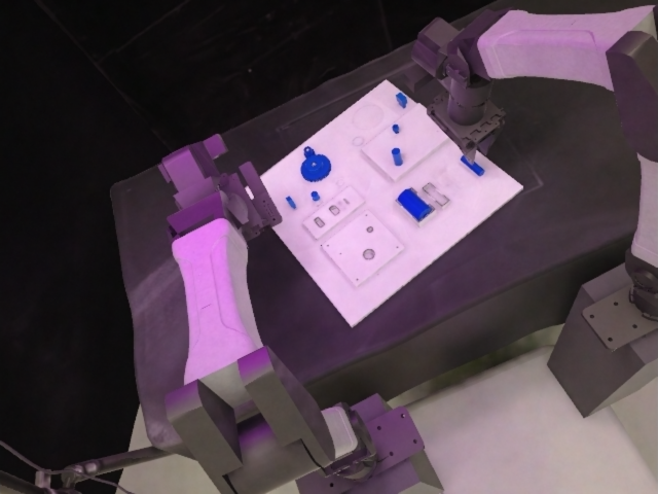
dist the large blue round gear near (317, 176) to the large blue cylinder near (409, 199)	20.3 cm
sensor-to-large blue cylinder near (409, 199) distance	89.0 cm
the large blue round gear near (317, 176) vs pixel (8, 466) nearer	the large blue round gear near (317, 176)
pixel (554, 415) camera range	118.0 cm
camera range to pixel (209, 292)	45.4 cm
